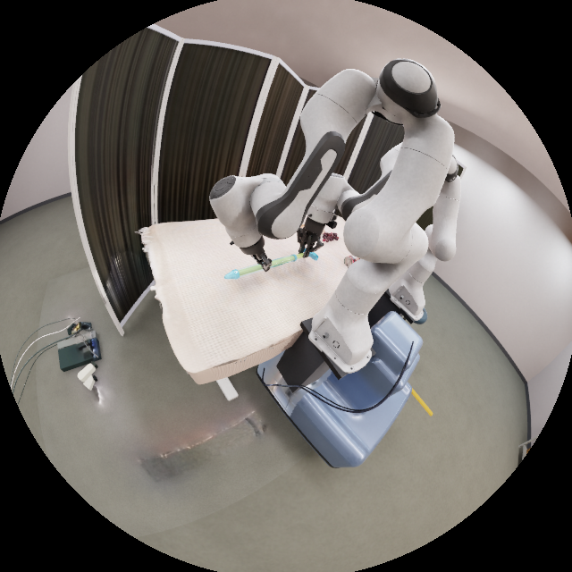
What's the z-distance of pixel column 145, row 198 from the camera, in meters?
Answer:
Somewhere near 0.93 m.
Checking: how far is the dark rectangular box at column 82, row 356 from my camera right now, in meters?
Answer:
It's 0.75 m away.
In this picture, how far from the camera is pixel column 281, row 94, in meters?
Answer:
0.97 m.
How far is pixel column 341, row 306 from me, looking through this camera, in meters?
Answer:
About 0.49 m.
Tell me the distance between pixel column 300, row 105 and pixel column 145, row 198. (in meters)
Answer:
Estimated: 1.44 m.
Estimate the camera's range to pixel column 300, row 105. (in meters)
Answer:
Its depth is about 1.24 m.
